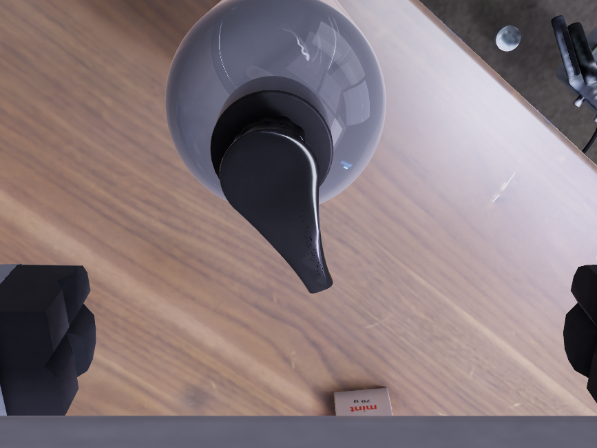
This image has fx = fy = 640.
What's the camera's distance to the point at x=549, y=36? A rough figure will do. Tell me briefly. Depth: 117 centimeters.
So how far away from us is the point at x=465, y=319 in this picture? A rough figure will do. Tell me briefly. Somewhere near 38 centimeters.
Report the depth value at the point at x=430, y=111. A rough figure will do. Answer in a sentence. It's about 33 centimeters away.
What's the range from the camera to the point at x=76, y=125? A rough figure will do. Answer in a sentence. It's roughly 33 centimeters from the lens.
What distance separates the point at x=14, y=327 from the camera? A rough figure will do. Tell me briefly. Around 9 centimeters.
Give the depth of the point at x=115, y=347 relative to the camera. A rough figure will do. Tell me briefly. 39 centimeters from the camera.
Determine the distance from the point at x=14, y=327 to the point at x=512, y=410. A rough figure will do. Tell me briefly. Approximately 39 centimeters.
How far is the point at x=512, y=410 from where the picture was taken? A rough figure will do. Answer in a sentence. It's 41 centimeters away.
